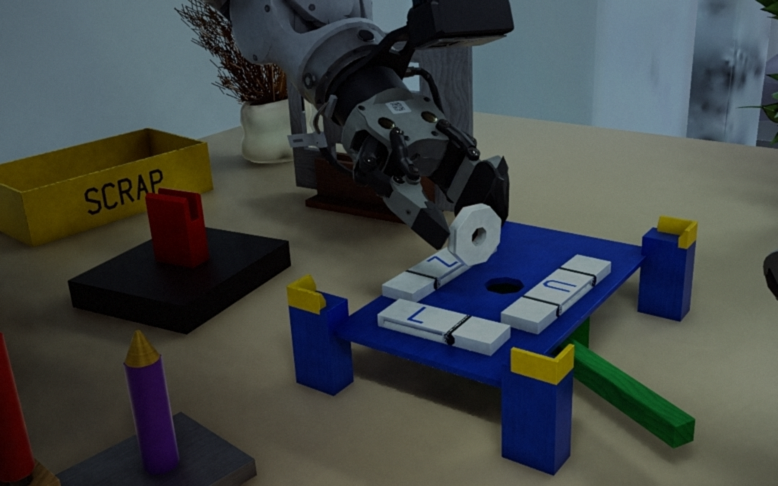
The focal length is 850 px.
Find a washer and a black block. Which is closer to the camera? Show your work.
Washer: at (458, 229), depth: about 56.4 cm
Black block: at (186, 263), depth: about 75.6 cm
Compare the depths: 56.4 < 75.6
Closer to the camera: washer
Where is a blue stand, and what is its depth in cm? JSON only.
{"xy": [523, 380], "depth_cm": 49.3}
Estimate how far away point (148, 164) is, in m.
0.97
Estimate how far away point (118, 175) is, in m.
0.95
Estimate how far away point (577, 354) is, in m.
0.57
